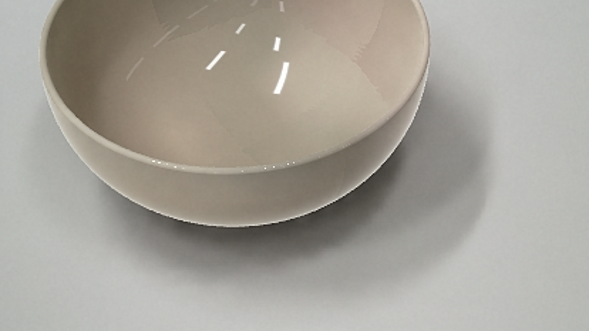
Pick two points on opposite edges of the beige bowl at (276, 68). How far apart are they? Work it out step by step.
Real size: about 15.1 cm
Edges: (41, 73), (426, 73)
Size in pixels = 426 - 41 = 385 px
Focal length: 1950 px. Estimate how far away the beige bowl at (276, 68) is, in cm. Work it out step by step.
Distance = focal length * real size / size in pixels = 1950 * 15.1 / 385 = 76.5 cm
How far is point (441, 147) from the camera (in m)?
0.807
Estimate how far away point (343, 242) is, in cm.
76.9
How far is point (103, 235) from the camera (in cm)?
77.2
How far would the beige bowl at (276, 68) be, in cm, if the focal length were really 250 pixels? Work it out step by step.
Distance = focal length * real size / size in pixels = 250 * 15.1 / 385 = 9.8 cm
